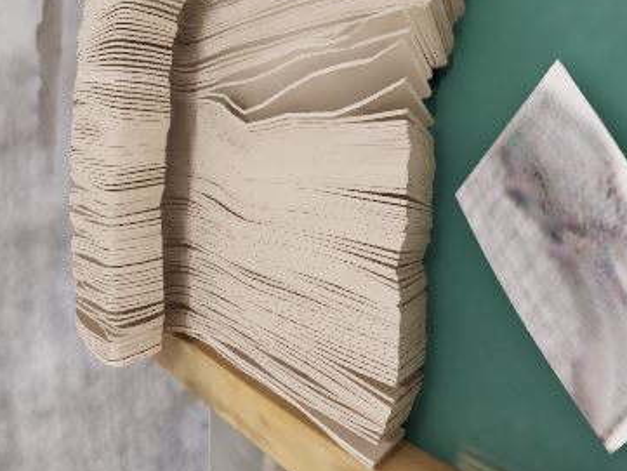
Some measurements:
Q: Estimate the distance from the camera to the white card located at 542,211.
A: 17.8 cm
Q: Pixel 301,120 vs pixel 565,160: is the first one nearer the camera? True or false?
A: False
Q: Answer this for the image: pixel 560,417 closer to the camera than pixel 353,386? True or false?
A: True
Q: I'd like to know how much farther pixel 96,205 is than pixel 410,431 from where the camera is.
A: 6.7 cm
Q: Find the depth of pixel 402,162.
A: 20.4 cm
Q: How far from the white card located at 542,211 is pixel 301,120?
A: 10.5 cm
